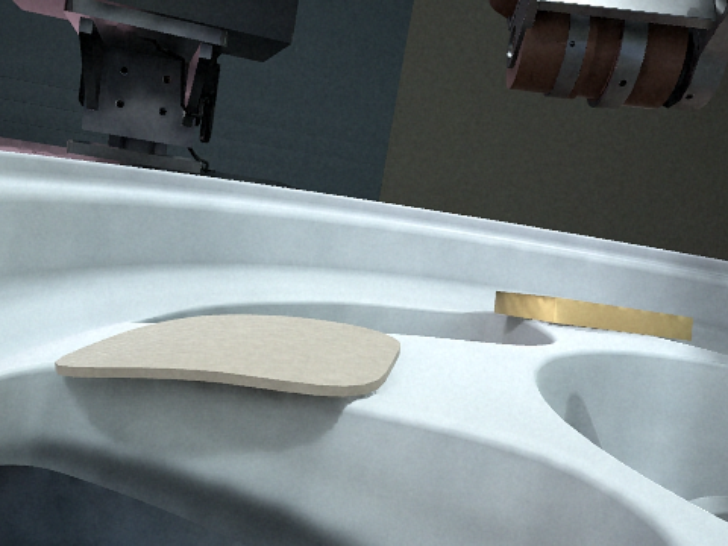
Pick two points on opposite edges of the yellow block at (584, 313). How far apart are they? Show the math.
Physical span ≈ 7.8 cm
Endpoints: (494, 301), (691, 329)
Span in pixels = √((691 − 494)² + (329 − 301)²) = 199 px
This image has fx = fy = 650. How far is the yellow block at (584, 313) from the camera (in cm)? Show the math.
Depth = focal length × physical span ÷ span in pixels = 650 × 7.8 ÷ 199 = 25.5 cm
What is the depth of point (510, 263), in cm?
35.2
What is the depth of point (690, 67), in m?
0.453
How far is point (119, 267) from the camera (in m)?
0.229
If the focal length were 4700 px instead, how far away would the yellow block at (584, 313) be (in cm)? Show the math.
Depth = focal length × physical span ÷ span in pixels = 4700 × 7.8 ÷ 199 = 184.2 cm
